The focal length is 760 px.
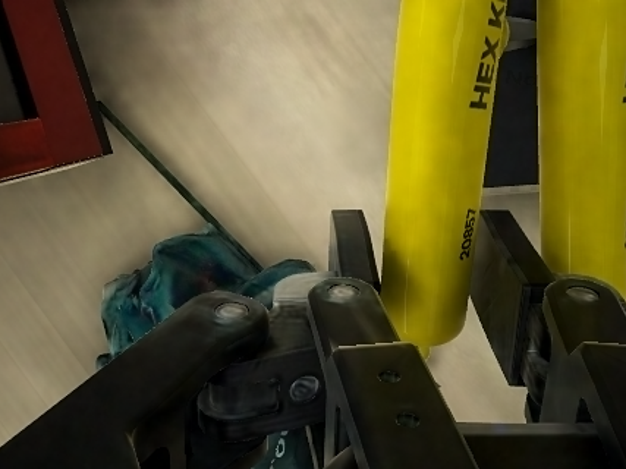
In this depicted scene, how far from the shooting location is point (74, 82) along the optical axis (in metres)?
0.36

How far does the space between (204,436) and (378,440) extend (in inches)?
1.98

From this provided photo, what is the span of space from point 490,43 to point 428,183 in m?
0.03

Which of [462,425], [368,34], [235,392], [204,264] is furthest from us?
[204,264]

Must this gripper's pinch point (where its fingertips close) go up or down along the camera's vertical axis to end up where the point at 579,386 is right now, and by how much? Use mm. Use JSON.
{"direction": "down", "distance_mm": 17}

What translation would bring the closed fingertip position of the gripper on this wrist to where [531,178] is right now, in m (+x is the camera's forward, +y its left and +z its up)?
(0.132, -0.064, 0.026)

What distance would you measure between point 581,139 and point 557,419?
0.06 metres

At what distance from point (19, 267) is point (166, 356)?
1.268 feet

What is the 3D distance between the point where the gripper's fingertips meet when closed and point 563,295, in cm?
5.0

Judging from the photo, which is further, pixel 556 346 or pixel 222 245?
pixel 222 245

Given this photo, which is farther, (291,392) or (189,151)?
(189,151)

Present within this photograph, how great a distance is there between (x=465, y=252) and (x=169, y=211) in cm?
28.3

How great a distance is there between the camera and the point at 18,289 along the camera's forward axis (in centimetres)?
46.4

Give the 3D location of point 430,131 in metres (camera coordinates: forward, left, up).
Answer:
(0.139, -0.021, 0.019)

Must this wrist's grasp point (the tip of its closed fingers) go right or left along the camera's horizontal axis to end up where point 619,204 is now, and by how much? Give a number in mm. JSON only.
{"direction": "right", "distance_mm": 39}

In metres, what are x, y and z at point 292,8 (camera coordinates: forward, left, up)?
(0.363, 0.010, 0.108)

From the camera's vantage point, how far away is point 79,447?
0.09 metres

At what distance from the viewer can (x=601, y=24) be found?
14.3cm

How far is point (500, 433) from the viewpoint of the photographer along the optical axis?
0.10 m

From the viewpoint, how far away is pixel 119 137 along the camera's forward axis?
1.356ft

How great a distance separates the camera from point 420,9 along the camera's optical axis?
0.440 ft

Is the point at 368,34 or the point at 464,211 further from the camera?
the point at 368,34

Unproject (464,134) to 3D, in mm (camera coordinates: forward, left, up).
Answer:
(140, -28, 18)

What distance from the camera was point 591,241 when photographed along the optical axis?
0.16 m

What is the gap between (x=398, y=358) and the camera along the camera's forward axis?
9.9 cm

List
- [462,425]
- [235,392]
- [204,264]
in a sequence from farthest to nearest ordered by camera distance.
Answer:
[204,264] → [235,392] → [462,425]
